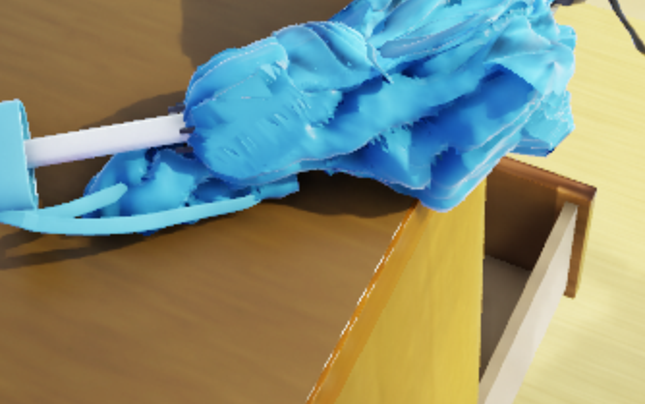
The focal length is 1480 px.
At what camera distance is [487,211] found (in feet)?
4.27

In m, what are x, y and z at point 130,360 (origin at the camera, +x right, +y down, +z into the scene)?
(-0.077, 0.064, 0.594)

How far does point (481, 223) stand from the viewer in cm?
77.1

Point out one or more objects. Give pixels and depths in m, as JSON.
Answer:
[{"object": "blue umbrella", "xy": [381, 82], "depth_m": 0.591}]

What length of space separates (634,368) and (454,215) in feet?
5.08

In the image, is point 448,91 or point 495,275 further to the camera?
point 495,275

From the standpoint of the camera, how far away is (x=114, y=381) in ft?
1.94

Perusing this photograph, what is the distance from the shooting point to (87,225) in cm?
60.1

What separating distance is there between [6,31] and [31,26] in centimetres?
1.2

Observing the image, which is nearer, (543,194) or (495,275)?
(543,194)

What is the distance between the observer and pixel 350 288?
0.60 metres

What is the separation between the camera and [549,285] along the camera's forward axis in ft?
4.08

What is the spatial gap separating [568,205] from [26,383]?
714 mm

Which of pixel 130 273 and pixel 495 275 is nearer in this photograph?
pixel 130 273

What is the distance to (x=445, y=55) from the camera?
58.8cm

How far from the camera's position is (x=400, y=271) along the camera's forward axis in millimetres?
639

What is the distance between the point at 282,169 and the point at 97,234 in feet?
0.29

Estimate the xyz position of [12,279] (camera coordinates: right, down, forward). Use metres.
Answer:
(-0.131, 0.032, 0.618)
